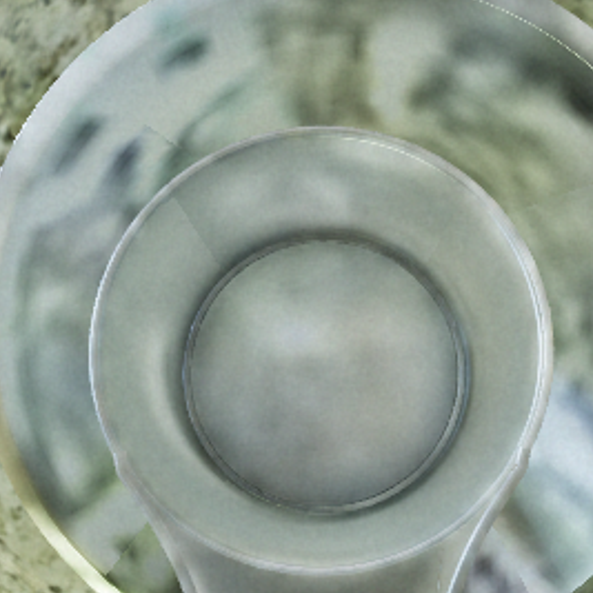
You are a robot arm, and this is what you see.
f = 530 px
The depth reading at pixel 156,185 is 4.1 inches.
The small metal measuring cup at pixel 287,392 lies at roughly 3.5 inches from the camera.
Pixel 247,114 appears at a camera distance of 4.0 inches.
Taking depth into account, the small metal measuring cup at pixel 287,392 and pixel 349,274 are 0.9 inches apart.
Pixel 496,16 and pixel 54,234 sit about 3.2 inches from each other.
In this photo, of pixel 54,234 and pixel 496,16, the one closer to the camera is pixel 496,16.
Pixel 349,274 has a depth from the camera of 3.7 inches.
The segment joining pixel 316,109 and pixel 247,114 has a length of 0.5 inches.
